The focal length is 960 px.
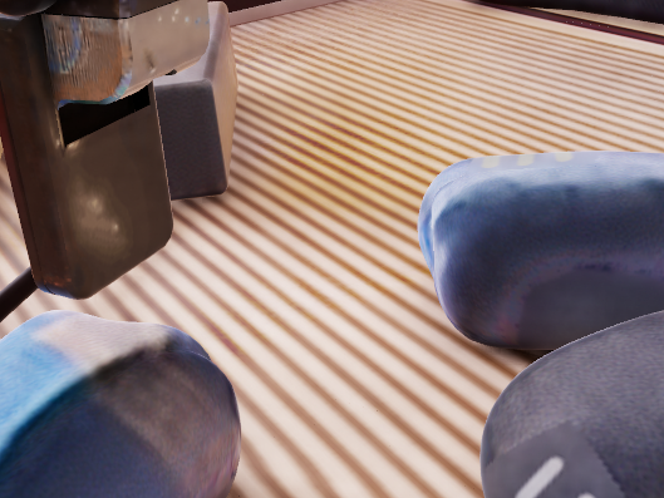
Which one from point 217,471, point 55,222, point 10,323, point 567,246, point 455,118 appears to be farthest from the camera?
point 455,118

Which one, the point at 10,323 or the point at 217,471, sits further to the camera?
the point at 10,323

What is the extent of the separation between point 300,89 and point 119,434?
0.319m

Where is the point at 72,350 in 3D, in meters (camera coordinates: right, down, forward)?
(-0.049, 0.019, 0.184)

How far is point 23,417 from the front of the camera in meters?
0.167

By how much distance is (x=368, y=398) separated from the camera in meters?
0.237

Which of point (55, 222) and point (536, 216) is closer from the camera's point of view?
point (55, 222)

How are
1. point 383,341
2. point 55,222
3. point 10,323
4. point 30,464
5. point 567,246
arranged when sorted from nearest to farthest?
point 55,222, point 30,464, point 567,246, point 383,341, point 10,323

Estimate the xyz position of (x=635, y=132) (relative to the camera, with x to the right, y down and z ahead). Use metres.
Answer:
(0.119, -0.046, 0.375)

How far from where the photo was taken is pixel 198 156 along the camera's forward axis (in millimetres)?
348

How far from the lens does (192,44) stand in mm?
115

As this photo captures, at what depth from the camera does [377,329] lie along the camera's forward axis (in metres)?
0.265

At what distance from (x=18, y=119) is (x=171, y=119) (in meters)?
0.231

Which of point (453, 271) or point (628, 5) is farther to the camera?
point (628, 5)

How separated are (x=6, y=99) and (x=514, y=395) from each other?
10.4 centimetres

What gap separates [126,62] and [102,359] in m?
0.088

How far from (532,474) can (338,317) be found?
0.115 m

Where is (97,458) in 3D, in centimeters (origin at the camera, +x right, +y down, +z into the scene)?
(-4.0, 3.6, 16.6)

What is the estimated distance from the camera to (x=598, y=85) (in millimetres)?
430

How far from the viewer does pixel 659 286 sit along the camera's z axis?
0.226 metres

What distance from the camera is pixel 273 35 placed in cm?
57.3

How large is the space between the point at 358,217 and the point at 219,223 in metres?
0.049

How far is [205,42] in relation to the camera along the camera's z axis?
11.7 centimetres
